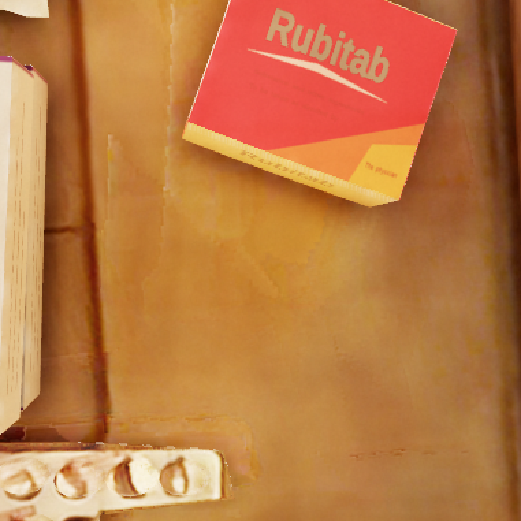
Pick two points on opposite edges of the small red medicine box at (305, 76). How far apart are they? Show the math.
Actual size ≈ 6.5 cm
Opposite edges: (214, 44), (426, 119)
Apparent size = √((426 − 214)² + (119 − 44)²) = 225 px
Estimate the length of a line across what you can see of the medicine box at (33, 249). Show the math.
Actual size ≈ 9.8 cm
Opposite edges: (33, 399), (34, 68)
Apparent size = √((34 − 33)² + (399 − 68)²) = 331 px
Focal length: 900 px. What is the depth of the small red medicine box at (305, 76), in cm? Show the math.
Distance from the camera = focal length × actual size / apparent size = 900 × 6.5 / 225 = 26.0 cm
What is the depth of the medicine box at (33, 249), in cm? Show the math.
Distance from the camera = focal length × actual size / apparent size = 900 × 9.8 / 331 = 26.6 cm
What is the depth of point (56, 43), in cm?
28.8
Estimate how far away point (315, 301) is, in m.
0.296
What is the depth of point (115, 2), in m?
0.290
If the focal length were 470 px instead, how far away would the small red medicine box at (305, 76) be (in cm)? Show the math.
Distance from the camera = focal length × actual size / apparent size = 470 × 6.5 / 225 = 13.6 cm
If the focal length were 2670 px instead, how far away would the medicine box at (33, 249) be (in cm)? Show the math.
Distance from the camera = focal length × actual size / apparent size = 2670 × 9.8 / 331 = 79.1 cm
